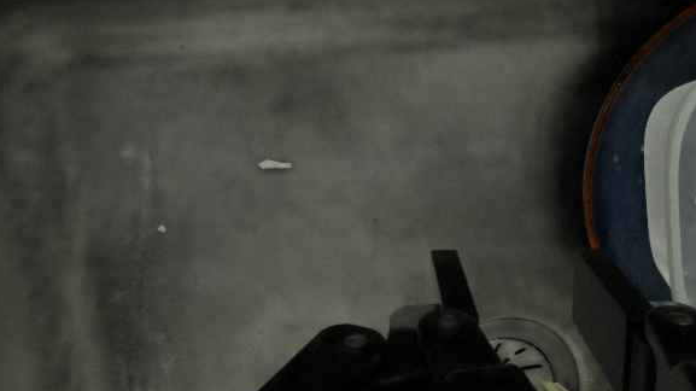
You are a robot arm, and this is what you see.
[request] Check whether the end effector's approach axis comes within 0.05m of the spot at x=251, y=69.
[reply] No.
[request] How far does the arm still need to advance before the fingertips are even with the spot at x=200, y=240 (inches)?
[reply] 6.1in more.
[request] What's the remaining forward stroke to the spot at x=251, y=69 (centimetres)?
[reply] Still 16.2cm.
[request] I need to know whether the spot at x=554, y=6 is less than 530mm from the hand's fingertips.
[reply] Yes.
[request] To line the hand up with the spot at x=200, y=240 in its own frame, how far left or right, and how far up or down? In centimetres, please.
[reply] You'd move 13.3cm left and 4.9cm down.
